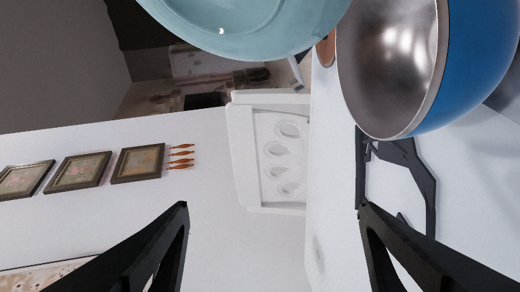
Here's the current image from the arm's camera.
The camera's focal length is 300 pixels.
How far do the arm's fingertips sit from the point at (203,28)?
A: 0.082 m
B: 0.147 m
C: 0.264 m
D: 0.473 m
B
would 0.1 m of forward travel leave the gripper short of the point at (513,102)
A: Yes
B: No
B
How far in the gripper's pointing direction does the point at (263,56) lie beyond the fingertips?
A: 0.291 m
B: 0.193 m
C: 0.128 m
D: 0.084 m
C
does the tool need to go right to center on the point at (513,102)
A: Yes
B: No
A
